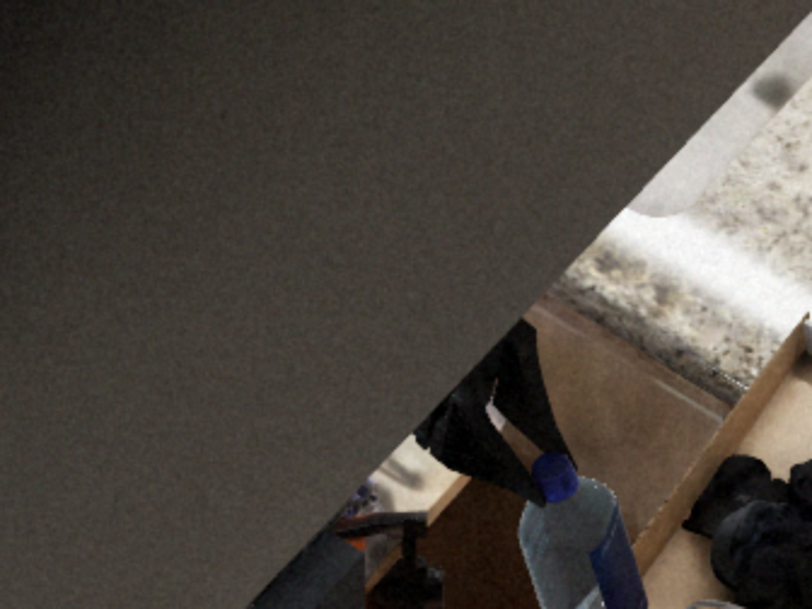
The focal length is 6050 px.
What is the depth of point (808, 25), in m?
5.26
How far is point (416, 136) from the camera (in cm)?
270.4
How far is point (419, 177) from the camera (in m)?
2.73
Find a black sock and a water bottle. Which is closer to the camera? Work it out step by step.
Black sock: pixel (714, 511), depth ≈ 477.8 cm
Water bottle: pixel (561, 569), depth ≈ 417.1 cm
Compare the depths: 417.1 < 477.8
Closer to the camera: water bottle
